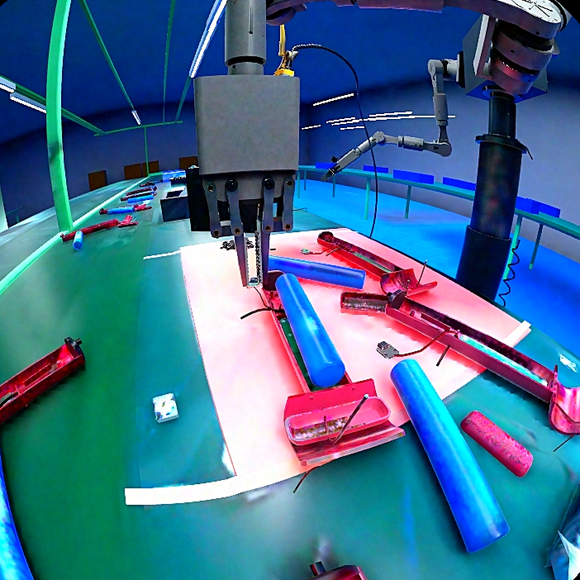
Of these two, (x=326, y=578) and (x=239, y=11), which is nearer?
(x=326, y=578)

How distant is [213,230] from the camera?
255 millimetres

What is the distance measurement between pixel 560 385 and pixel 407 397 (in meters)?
0.185

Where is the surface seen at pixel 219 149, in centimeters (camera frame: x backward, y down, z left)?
(-22.0, -12.5, 6.1)

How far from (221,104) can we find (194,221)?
43.8cm

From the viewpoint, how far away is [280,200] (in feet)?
0.946

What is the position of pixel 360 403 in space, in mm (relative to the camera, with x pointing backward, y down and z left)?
(-107, 47, -30)

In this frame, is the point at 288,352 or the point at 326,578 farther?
the point at 288,352

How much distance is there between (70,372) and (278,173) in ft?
0.883

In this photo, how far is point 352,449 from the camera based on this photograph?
0.423 ft

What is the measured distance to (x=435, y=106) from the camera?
0.875 m

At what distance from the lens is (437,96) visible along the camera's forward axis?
837 mm

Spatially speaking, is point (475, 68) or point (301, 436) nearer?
point (301, 436)

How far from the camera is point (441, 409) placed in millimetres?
146

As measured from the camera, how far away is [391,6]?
159mm

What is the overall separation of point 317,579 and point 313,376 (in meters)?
0.123

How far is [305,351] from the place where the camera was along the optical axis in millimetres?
192
